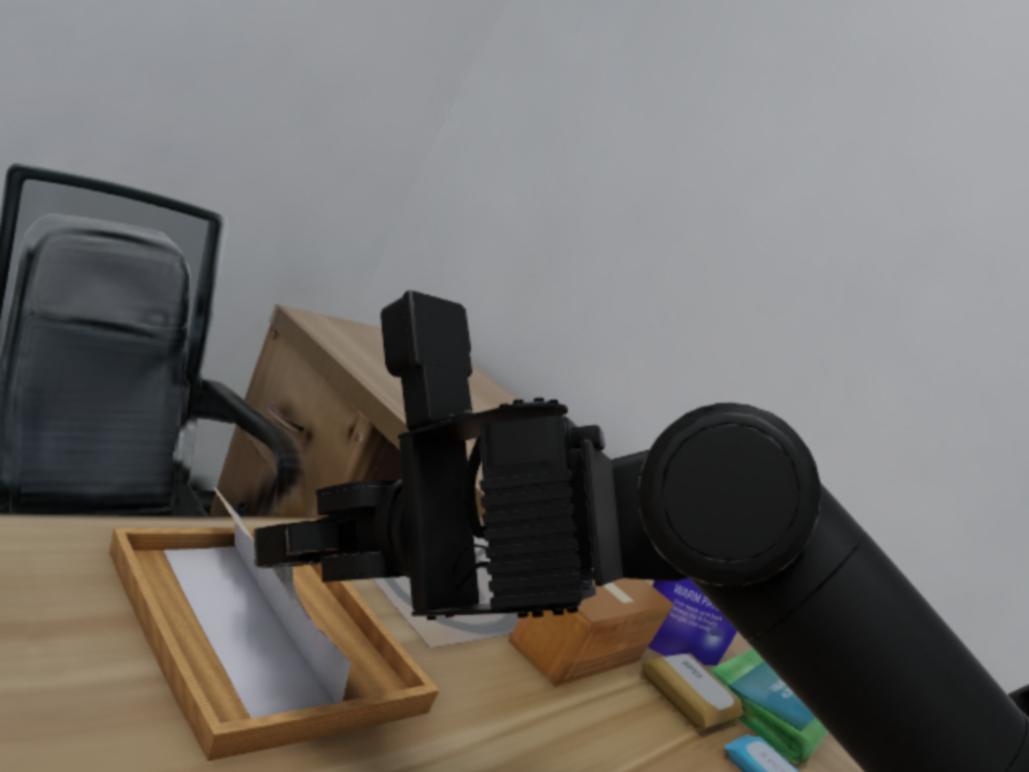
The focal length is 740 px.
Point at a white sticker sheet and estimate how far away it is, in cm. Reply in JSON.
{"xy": [277, 644], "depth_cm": 51.4}
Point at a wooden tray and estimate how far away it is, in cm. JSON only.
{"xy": [190, 682], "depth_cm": 41.7}
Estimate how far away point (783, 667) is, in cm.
30.8
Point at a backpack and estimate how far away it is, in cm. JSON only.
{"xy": [81, 387], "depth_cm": 94.8}
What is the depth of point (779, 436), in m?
0.285
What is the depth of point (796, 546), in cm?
28.5
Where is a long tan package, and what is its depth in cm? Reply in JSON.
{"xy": [675, 672], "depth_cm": 73.9}
